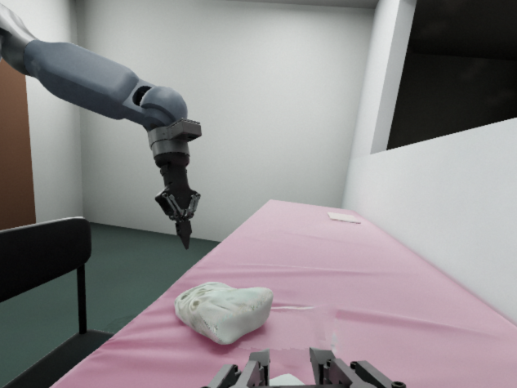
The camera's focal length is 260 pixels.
Along the tool's pointing axis, how far past the tip is the spot at pixel (x=204, y=332), in inches? Leave out the unit. -> 8.5
Along the tool's pointing axis, how far past the tip is the spot at pixel (x=245, y=332), in inches? Leave out the unit. -> 9.1
Along the tool's pointing axis, how far past the tip is the spot at pixel (x=193, y=194), in inches? Leave out the unit. -> 12.5
In the photo, does the spot at pixel (x=204, y=332) appear to the left of the hand? -> Yes
